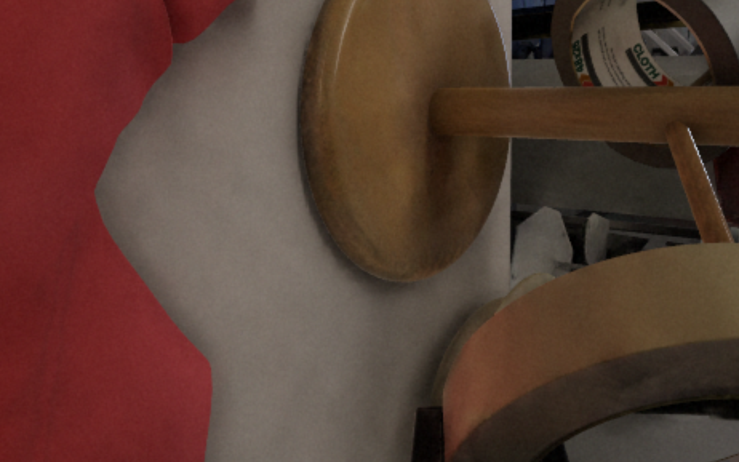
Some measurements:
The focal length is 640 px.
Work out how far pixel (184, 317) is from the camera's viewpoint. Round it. Around 23 cm
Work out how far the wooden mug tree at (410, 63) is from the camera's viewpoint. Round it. Around 29 cm
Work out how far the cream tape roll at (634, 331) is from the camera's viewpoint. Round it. Around 11 cm
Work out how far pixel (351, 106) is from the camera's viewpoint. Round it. Around 26 cm
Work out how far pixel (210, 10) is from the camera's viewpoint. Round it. Around 19 cm
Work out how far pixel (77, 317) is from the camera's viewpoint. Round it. Around 18 cm
